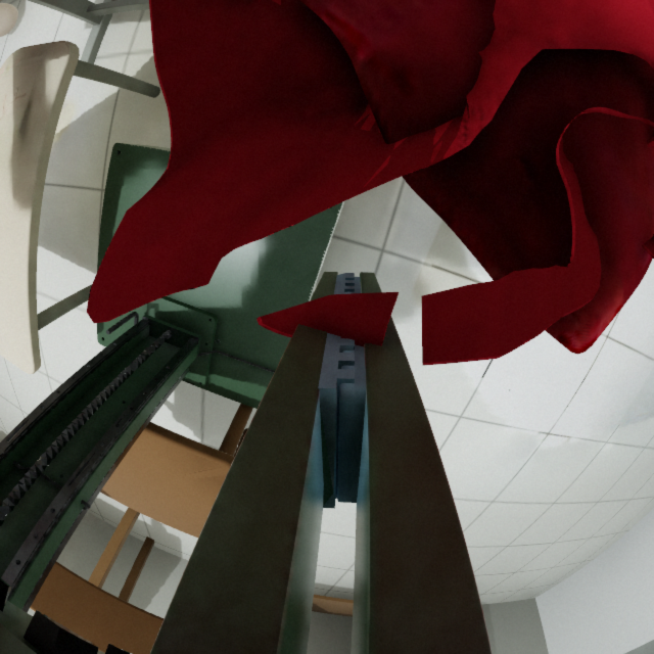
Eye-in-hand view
Point (150, 368) lies at roughly 21.5 in from the camera.
From where the picture was taken, point (562, 489) is about 47.4 in away.
Seen from the camera, point (322, 549) lies at a depth of 58.6 in.
Measured from the camera, point (243, 426) is 27.4 in away.
The depth of point (151, 310) is 25.4 in.
Looking at point (563, 449) and point (213, 33), the one further back is point (563, 449).
A string stretched from point (150, 368) to point (243, 426) would measure 10.0 in.
